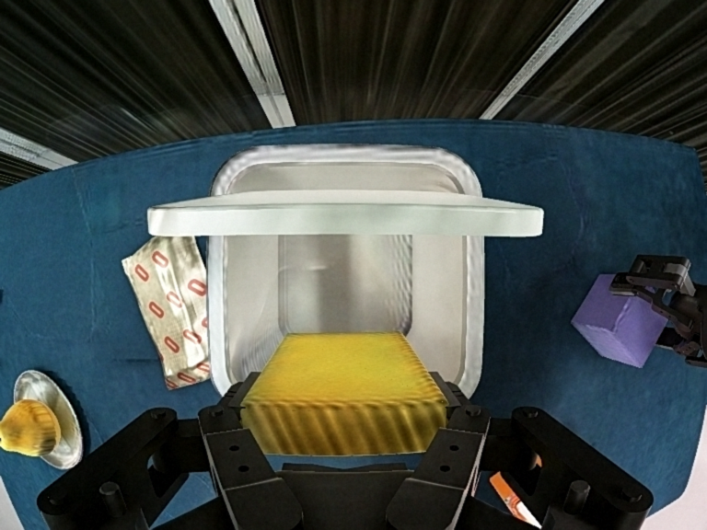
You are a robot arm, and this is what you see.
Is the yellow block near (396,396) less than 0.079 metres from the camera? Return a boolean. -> false
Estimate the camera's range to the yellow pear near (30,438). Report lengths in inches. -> Looks like 10.0 inches.
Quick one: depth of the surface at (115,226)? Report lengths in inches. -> Maybe 13.1 inches.
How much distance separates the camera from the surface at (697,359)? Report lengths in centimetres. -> Around 22.5 centimetres.
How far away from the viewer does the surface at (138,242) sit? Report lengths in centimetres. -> It's about 33.2 centimetres away.
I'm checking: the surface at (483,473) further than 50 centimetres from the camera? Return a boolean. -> false
